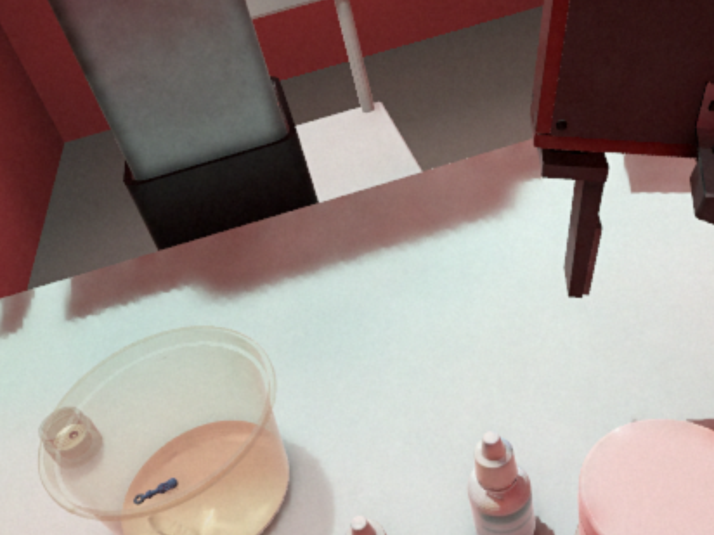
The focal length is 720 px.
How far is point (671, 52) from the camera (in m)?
0.27
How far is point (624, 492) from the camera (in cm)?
12.2
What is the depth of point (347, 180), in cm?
122.1
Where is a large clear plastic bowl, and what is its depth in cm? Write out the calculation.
Location: (99, 445)
Edges: (83, 375), (280, 503)
Apparent span = √((280 - 83)² + (503 - 375)²) = 235 px
True span ≈ 13.0 cm
Depth = focal length · true span / apparent span = 720 · 13.0 / 235 = 39.8 cm
